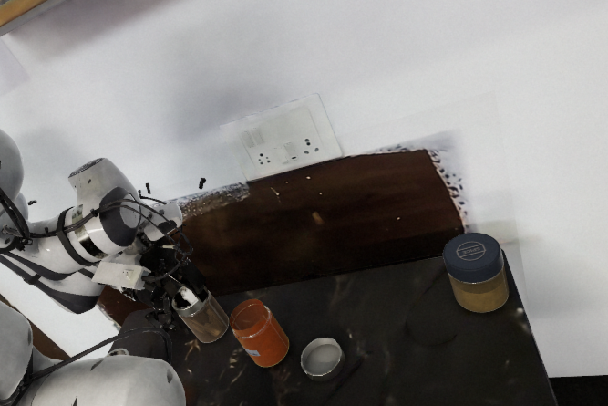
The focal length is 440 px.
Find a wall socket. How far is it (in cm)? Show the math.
Position in the image: (260, 146)
Opposite edges: (234, 156), (330, 123)
Apparent size = sqrt((330 - 234)^2 + (156 - 123)^2) = 102 px
Physical size: about 23.2 cm
Depth = focal length * physical size / apparent size = 440 * 23.2 / 102 = 100.1 cm
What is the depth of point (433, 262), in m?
0.86
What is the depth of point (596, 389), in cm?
122.2
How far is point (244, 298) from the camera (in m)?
1.01
